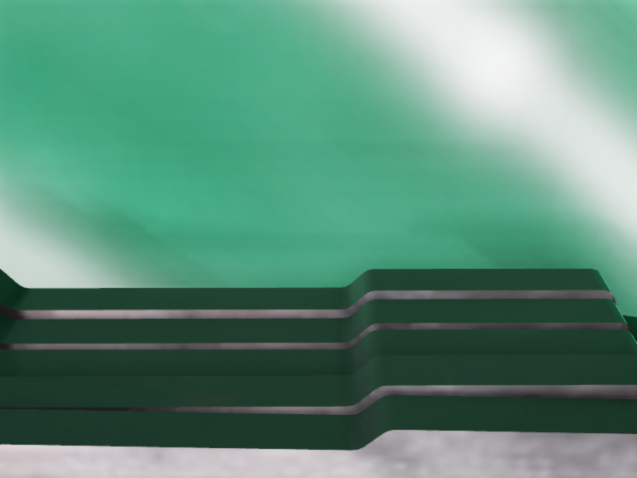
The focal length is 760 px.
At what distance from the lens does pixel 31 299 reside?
7.2 cm

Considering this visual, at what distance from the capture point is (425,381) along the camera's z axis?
2.31 inches

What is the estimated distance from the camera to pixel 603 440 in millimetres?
55

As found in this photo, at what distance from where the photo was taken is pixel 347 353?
66mm

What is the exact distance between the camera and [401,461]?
0.06 metres

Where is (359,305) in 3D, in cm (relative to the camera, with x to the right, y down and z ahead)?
(0.4, 0.6, 7.1)

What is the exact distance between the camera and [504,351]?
0.06 meters

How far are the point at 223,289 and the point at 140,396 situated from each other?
0.64 inches

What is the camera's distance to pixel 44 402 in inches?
2.35

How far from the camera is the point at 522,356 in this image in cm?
6.1

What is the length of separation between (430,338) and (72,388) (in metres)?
0.03

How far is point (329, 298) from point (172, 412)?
0.066ft

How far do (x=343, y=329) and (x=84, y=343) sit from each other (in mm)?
23

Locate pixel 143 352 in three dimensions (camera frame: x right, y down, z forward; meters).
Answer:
(-0.015, 0.010, 0.066)

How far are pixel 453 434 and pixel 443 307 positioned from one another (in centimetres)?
1.6

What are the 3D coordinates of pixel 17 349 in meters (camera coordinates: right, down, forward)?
(-0.027, 0.010, 0.067)

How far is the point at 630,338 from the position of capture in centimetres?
6.5
